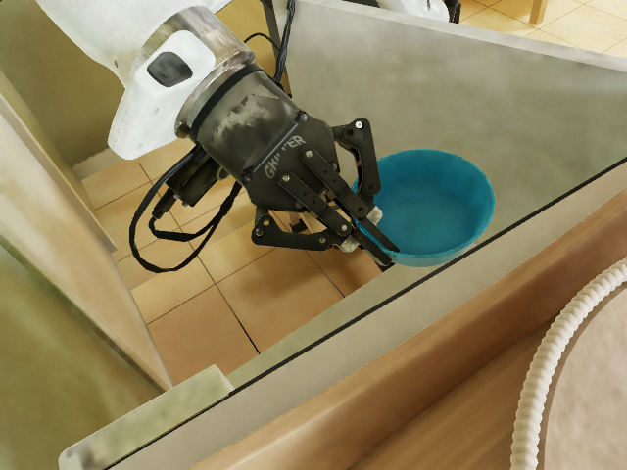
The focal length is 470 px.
Next: the point at 600,421 or the point at 533,238, which is closer to the camera?
Answer: The point at 600,421 is closer.
Next: the point at 521,200 or the point at 142,120, which is closer to the camera?
Answer: The point at 142,120 is closer.
Next: the point at 294,97 or the point at 574,301, which is closer to the camera?
Answer: The point at 574,301 is closer.
What is the depth value of the point at 394,31?
Answer: 471mm from the camera.
How far apart are the point at 142,120 and the point at 574,301 in real space, point to point?
Answer: It comes to 254mm.
How far off is the point at 533,238 from the point at 521,200?
Answer: 262mm or so.
